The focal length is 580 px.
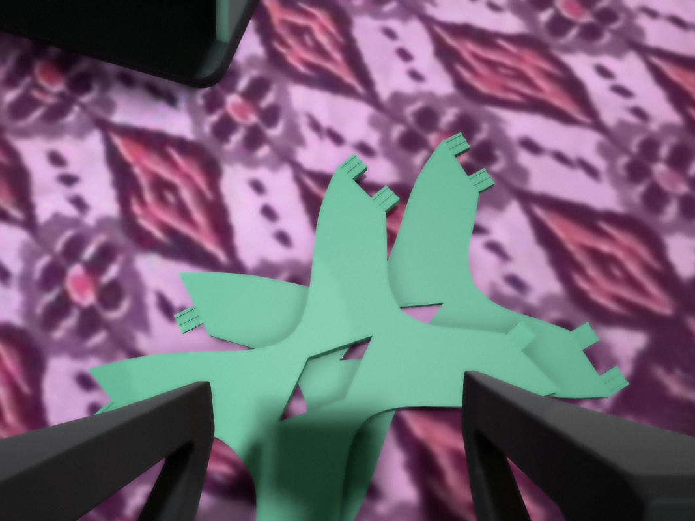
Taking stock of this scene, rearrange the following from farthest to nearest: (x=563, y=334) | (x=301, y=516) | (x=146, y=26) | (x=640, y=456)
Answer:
(x=146, y=26)
(x=563, y=334)
(x=301, y=516)
(x=640, y=456)

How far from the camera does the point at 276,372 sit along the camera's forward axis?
222 mm

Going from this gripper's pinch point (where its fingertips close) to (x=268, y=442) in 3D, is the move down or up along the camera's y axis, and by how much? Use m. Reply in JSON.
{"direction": "down", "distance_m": 0.035}

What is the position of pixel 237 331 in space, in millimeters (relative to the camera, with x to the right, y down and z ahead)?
(-44, 28, 233)

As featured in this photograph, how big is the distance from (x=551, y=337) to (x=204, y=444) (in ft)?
0.501

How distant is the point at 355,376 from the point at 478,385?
113 mm

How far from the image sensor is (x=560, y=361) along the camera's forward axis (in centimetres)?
22.7

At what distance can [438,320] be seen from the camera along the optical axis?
9.16 inches

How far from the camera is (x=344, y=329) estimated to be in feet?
0.742

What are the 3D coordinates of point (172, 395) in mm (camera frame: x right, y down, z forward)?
(-33, 26, 112)

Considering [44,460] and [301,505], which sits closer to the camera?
[44,460]

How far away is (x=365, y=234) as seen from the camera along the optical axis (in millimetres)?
237

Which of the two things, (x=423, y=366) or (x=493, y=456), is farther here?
(x=423, y=366)

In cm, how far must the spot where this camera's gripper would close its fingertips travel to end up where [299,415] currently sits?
9.0

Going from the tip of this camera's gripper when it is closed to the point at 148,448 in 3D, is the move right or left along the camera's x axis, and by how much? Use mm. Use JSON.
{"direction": "left", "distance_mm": 30}

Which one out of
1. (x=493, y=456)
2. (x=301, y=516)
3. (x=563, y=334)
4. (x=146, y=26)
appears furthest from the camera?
(x=146, y=26)

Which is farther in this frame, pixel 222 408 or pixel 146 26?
pixel 146 26

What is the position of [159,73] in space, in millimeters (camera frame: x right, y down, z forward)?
(-85, -85, 268)

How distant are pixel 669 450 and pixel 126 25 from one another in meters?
0.279

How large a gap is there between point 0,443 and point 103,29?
0.789 ft

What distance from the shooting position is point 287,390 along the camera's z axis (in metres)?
0.220

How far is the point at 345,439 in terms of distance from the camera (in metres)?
0.214

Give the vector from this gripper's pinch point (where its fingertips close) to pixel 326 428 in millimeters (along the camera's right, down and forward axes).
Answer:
(-6, 30, 83)

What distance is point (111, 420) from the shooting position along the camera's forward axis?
9.1 cm

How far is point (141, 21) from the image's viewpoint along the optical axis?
270mm

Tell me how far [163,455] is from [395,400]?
0.416 feet
